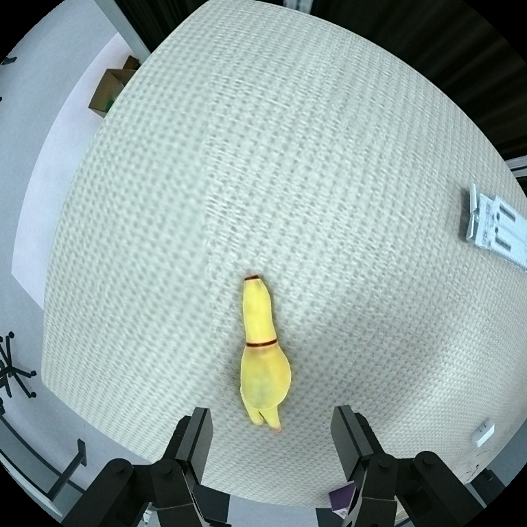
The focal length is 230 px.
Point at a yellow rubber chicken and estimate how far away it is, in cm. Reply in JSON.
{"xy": [256, 384], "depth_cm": 14.8}
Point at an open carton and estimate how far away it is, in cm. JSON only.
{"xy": [113, 84], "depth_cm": 58.7}
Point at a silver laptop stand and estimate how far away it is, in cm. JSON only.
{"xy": [495, 223], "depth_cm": 15.0}
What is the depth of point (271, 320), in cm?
16.5
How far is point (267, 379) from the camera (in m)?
0.148
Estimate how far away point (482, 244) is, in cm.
15.4
